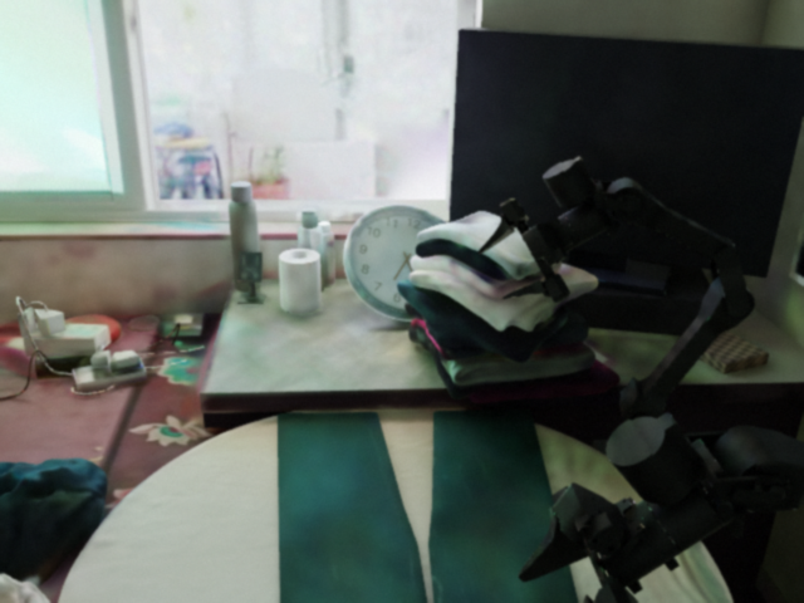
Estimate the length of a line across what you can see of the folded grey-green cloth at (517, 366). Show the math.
Actual span ≈ 30.5 cm
Opposite edges: (446, 370), (594, 362)
Span in pixels = √((594 − 446)² + (370 − 362)²) = 148 px
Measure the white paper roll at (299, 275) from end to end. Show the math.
Actual span ≈ 15.9 cm
Opposite edges: (298, 248), (301, 313)
Span in pixels = √((301 − 298)² + (313 − 248)²) = 65 px
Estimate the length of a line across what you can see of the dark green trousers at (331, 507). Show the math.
Actual span ≈ 20.9 cm
Opposite edges: (278, 507), (404, 507)
Span in pixels = 404 − 278 = 126 px
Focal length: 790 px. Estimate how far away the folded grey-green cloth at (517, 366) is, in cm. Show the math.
Depth = focal length × actual span ÷ span in pixels = 790 × 30.5 ÷ 148 = 162.8 cm
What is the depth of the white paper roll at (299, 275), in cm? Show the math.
Depth = focal length × actual span ÷ span in pixels = 790 × 15.9 ÷ 65 = 193.2 cm
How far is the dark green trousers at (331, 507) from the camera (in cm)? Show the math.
Depth = focal length × actual span ÷ span in pixels = 790 × 20.9 ÷ 126 = 131.0 cm
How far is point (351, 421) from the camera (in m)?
1.553
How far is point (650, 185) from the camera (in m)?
1.790
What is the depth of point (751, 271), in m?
1.775
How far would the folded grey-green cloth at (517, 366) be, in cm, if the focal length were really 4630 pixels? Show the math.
Depth = focal length × actual span ÷ span in pixels = 4630 × 30.5 ÷ 148 = 954.2 cm
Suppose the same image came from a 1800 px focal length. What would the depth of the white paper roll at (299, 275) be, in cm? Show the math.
Depth = focal length × actual span ÷ span in pixels = 1800 × 15.9 ÷ 65 = 440.3 cm
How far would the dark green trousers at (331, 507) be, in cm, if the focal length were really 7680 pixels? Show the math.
Depth = focal length × actual span ÷ span in pixels = 7680 × 20.9 ÷ 126 = 1273.9 cm
